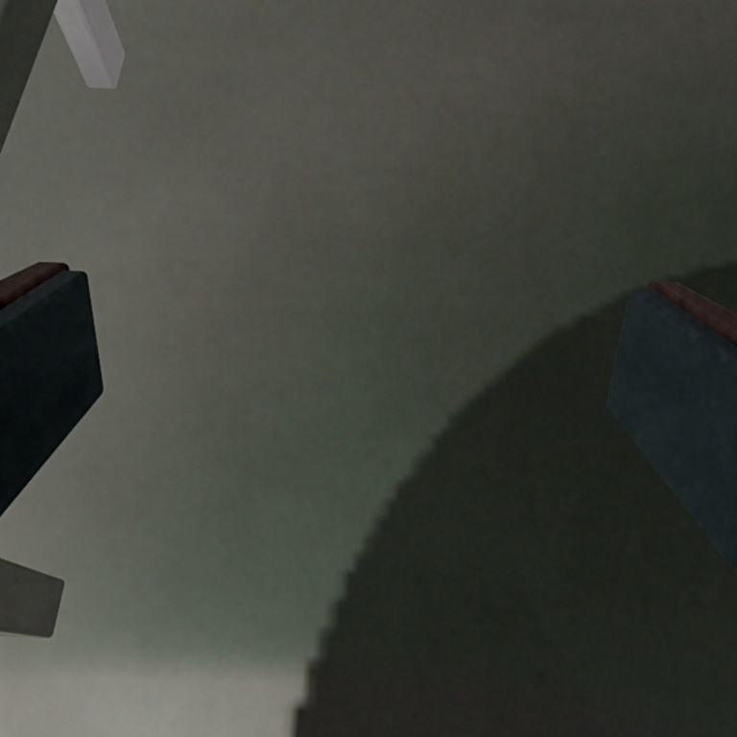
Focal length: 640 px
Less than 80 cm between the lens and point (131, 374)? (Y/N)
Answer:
Y
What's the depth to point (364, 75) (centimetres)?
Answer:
Approximately 71.6 cm
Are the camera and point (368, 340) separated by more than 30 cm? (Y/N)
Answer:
Y
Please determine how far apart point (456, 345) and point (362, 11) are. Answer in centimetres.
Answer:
Approximately 45.3 cm
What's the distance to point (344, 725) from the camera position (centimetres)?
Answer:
Approximately 44.3 cm
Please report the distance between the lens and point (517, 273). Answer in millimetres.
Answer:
Approximately 610 mm
